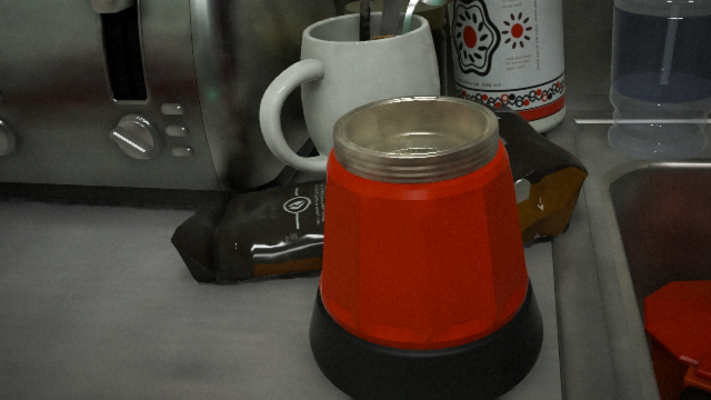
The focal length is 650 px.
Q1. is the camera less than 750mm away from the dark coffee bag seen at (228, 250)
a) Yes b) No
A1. a)

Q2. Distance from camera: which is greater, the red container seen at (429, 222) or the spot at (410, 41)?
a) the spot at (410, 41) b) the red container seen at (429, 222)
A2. a)

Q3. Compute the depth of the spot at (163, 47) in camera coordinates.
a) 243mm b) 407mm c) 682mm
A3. b)

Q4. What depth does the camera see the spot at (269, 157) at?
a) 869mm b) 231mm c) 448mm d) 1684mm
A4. c)

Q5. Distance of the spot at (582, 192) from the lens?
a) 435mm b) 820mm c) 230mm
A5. a)

